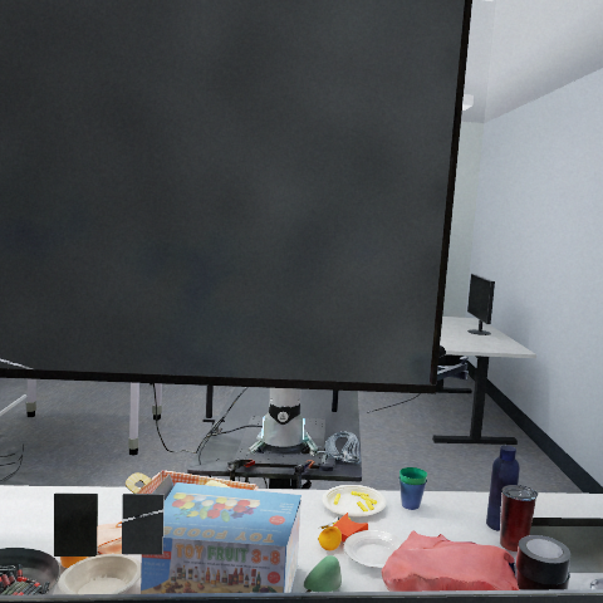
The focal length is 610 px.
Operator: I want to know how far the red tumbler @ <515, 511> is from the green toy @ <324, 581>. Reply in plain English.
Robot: About 0.50 meters.
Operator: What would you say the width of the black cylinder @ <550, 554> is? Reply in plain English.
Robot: Probably around 0.11 meters.
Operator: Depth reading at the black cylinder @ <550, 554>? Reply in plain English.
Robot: I'd say 1.39 meters.
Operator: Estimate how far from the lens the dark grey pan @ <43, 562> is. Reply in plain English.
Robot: The depth is 1.30 meters.
